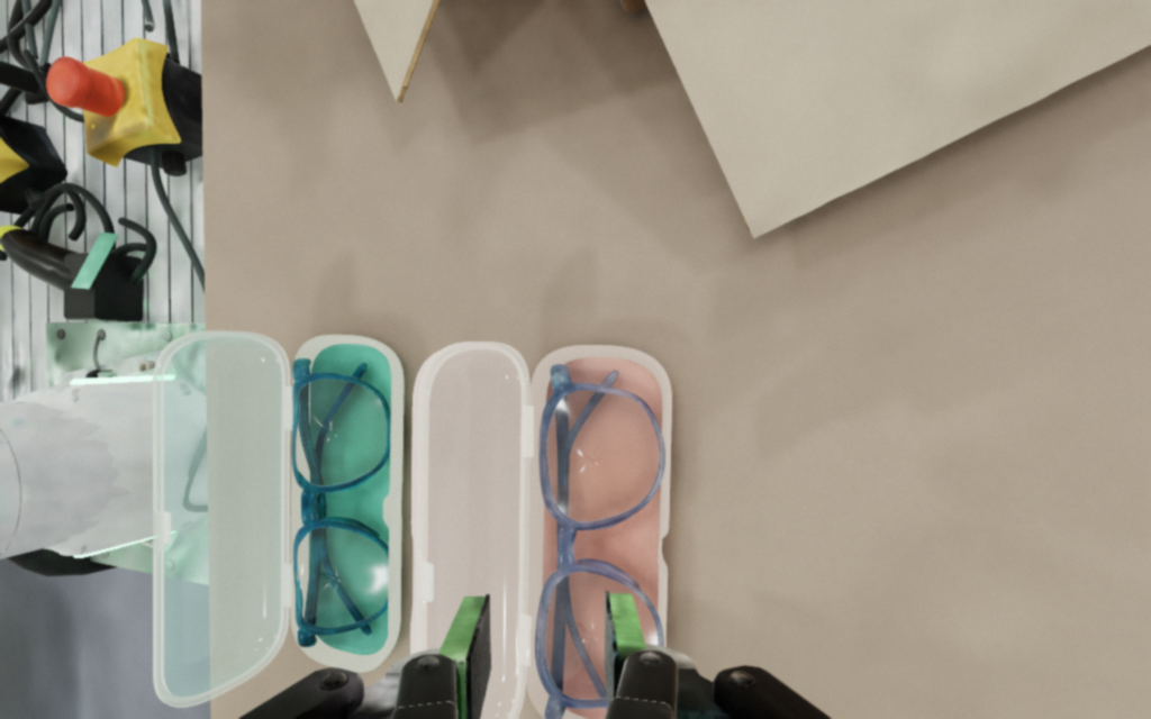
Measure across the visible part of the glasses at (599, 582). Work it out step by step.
Physical size ≈ 13.4 cm
Edge pixels: (599, 707), (601, 384)
Size in pixels = √((601 - 599)² + (707 - 384)²) = 323 px
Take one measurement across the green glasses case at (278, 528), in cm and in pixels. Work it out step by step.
Physical size ≈ 15.6 cm
Edge pixels: (278, 343), (278, 652)
Size in pixels = 652 - 343 = 309 px
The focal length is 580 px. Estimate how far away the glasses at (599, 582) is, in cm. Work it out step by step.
Depth = focal length × physical size / size in pixels = 580 × 13.4 / 323 = 24.1 cm
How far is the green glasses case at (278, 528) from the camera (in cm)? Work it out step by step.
Depth = focal length × physical size / size in pixels = 580 × 15.6 / 309 = 29.3 cm
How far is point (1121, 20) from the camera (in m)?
0.160
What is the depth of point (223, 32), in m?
0.326
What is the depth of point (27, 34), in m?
0.596
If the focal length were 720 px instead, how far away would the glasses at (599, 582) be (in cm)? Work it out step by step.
Depth = focal length × physical size / size in pixels = 720 × 13.4 / 323 = 29.9 cm
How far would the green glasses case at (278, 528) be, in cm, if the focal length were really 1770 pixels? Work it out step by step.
Depth = focal length × physical size / size in pixels = 1770 × 15.6 / 309 = 89.4 cm
